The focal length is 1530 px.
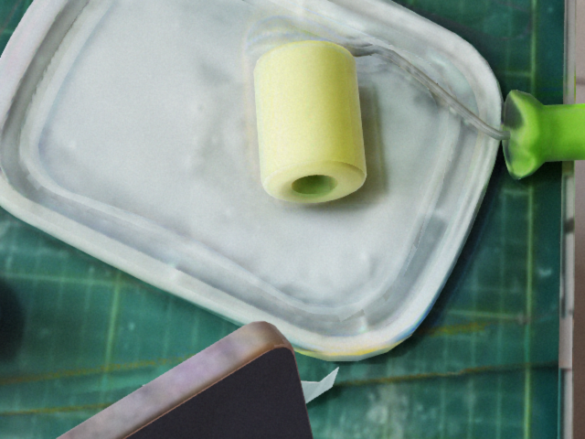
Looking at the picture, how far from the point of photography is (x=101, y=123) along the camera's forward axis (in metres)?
0.577

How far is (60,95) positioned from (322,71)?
105 millimetres

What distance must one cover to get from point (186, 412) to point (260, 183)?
0.866ft

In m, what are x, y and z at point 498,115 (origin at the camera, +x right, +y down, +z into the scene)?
(0.077, -0.039, 0.571)

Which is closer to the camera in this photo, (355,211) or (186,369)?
(186,369)

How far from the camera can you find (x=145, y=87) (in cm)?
58.3

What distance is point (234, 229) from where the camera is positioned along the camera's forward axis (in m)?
0.562

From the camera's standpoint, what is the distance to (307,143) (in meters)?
0.534

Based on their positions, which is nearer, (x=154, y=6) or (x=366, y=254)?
(x=366, y=254)

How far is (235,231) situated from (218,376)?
25.2 cm

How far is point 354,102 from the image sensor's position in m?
0.550

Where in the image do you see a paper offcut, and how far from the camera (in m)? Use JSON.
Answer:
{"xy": [325, 383], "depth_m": 0.534}

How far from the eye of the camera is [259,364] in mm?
315

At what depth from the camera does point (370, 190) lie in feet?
1.867

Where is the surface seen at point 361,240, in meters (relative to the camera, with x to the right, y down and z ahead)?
(0.025, 0.008, 0.561)

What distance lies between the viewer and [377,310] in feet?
1.800

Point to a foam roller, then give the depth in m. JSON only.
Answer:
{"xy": [292, 99], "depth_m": 0.541}

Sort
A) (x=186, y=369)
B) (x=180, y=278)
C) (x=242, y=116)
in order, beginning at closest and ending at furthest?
(x=186, y=369)
(x=180, y=278)
(x=242, y=116)

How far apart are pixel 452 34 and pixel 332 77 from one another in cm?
6.3
